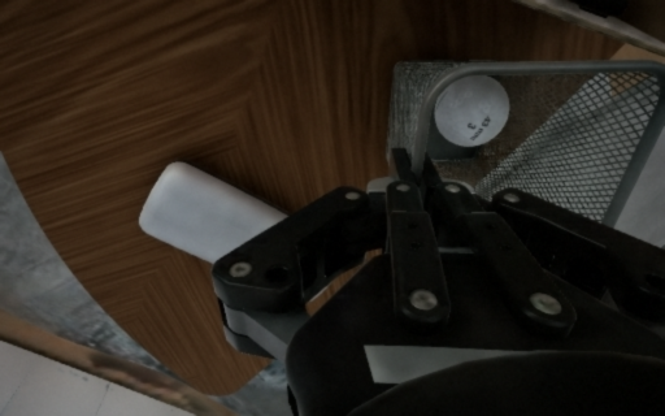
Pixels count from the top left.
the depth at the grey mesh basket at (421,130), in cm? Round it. 13
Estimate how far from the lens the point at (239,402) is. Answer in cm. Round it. 132
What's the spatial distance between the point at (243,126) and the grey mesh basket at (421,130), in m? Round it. 0.16
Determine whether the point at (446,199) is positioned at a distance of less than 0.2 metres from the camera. yes
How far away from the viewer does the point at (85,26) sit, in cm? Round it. 21
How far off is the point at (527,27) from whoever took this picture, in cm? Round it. 24
